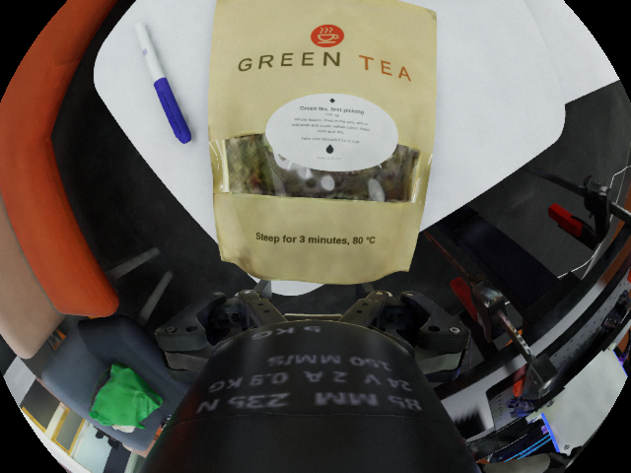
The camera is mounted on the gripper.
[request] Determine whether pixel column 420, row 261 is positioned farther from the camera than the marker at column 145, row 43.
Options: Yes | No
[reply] Yes
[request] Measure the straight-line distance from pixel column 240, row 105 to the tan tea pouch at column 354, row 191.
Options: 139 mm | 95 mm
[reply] 95 mm
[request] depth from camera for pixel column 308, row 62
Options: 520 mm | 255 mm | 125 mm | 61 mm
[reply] 125 mm
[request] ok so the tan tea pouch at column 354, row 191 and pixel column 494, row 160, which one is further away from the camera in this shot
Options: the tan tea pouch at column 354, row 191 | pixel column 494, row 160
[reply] pixel column 494, row 160
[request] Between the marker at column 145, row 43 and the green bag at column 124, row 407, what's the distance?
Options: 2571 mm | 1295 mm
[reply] 1295 mm
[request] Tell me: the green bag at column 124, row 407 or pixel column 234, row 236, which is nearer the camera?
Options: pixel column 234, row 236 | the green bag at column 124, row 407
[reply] pixel column 234, row 236
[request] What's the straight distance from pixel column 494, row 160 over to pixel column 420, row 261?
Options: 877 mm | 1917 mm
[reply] 877 mm
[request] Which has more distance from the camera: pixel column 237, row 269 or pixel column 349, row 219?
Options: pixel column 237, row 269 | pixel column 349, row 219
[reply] pixel column 237, row 269
